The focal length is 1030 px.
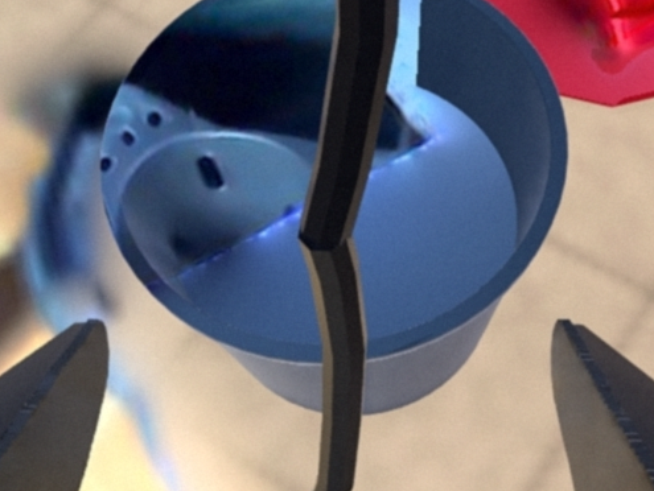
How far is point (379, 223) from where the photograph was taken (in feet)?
2.466

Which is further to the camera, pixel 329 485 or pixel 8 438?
pixel 329 485

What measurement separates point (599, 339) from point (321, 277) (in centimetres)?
3.5

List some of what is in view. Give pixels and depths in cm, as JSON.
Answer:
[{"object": "black cord", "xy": [337, 159], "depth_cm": 10.4}]

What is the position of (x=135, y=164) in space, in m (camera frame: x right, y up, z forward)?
(-0.130, 0.055, 0.700)

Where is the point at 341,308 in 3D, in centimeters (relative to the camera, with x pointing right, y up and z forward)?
(0.2, -0.7, 12.3)

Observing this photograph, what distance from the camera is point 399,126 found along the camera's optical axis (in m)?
0.787

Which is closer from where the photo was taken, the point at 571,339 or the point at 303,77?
the point at 571,339

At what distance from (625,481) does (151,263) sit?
1.927 ft

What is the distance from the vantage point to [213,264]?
75.0 cm

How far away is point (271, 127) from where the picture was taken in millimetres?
797

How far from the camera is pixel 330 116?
102 mm

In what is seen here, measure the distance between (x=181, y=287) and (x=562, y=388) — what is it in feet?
2.114

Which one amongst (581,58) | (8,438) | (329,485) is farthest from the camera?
(581,58)

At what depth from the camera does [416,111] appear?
79.1 cm

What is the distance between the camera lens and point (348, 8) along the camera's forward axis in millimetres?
91

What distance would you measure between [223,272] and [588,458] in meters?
0.667

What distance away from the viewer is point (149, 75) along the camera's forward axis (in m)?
0.702
